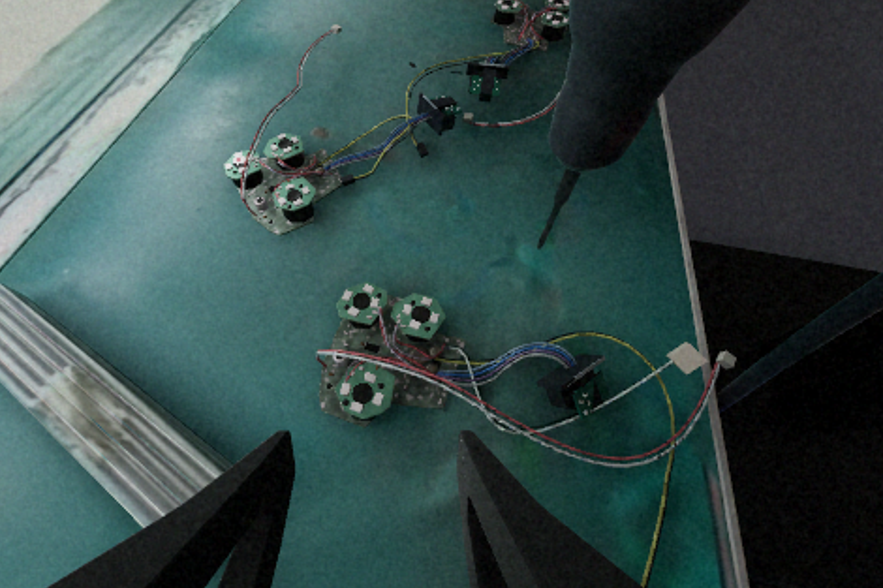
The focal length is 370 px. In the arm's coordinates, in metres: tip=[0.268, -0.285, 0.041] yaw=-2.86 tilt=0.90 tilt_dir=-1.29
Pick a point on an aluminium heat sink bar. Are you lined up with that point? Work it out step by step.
Aluminium heat sink bar: at (113, 417)
Spot straight below the gripper: (383, 464)
Gap right in the image ≈ -0.096 m
Gap up in the image ≈ 0.014 m
Image right, in the arm's axes = (cos(yaw), sin(yaw)) = (cos(-2.86), sin(-2.86)) = (-0.961, -0.278)
Image up, in the arm's axes = (-sin(yaw), cos(yaw)) = (0.278, -0.961)
Move = gap right × image right + gap up × image up = -0.096 × (-0.961, -0.278) + 0.014 × (0.278, -0.961) = (0.096, 0.013) m
Goal = tip + move = (0.268, -0.285) + (0.096, 0.013) = (0.364, -0.272) m
Distance to move = √(0.096² + 0.013²) = 0.097 m
Lined up (within 0.02 m)? 0.097 ≥ 0.02, so no
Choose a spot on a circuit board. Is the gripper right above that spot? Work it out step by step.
Circuit board: at (292, 173)
Spot straight below the gripper: (383, 464)
Gap right in the image ≈ -0.051 m
Gap up in the image ≈ 0.140 m
Image right, in the arm's axes = (cos(yaw), sin(yaw)) = (cos(-2.86), sin(-2.86)) = (-0.961, -0.278)
Image up, in the arm's axes = (-sin(yaw), cos(yaw)) = (0.278, -0.961)
Move = gap right × image right + gap up × image up = -0.051 × (-0.961, -0.278) + 0.140 × (0.278, -0.961) = (0.088, -0.120) m
Goal = tip + move = (0.268, -0.285) + (0.088, -0.120) = (0.356, -0.405) m
Distance to move = √(0.088² + (-0.120)²) = 0.149 m
Lined up (within 0.02 m)? 0.149 ≥ 0.02, so no
